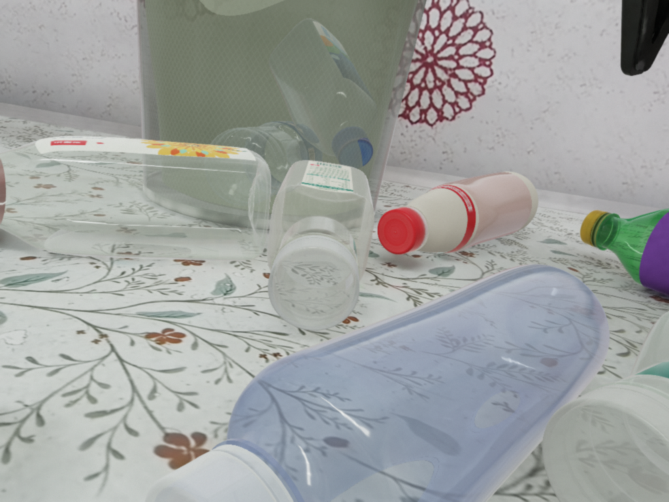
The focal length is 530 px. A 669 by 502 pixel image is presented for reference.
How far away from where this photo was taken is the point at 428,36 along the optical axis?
0.71 metres

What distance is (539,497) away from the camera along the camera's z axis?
0.17 m

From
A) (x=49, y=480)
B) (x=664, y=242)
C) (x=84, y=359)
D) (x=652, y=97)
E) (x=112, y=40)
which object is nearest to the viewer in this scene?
(x=49, y=480)

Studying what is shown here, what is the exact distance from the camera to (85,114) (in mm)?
804

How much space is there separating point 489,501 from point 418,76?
0.65 m

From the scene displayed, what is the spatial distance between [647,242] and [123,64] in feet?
2.34

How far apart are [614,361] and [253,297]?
187 millimetres

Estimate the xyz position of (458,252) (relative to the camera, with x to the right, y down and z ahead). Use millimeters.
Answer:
(99, 1, 422)

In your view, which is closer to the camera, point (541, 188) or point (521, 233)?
point (521, 233)

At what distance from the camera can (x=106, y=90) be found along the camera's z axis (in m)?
0.79

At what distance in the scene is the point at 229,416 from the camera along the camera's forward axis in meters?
0.18

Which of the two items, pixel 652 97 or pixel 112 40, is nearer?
pixel 652 97

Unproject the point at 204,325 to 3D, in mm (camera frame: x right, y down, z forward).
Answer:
(-59, 34, 243)

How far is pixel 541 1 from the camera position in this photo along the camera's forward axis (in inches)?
26.68

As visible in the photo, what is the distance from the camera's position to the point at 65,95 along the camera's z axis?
0.80 meters

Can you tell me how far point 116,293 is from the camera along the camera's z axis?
0.856ft

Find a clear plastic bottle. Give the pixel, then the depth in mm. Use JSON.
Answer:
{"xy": [308, 208], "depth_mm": 276}

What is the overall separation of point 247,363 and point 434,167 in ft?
1.94
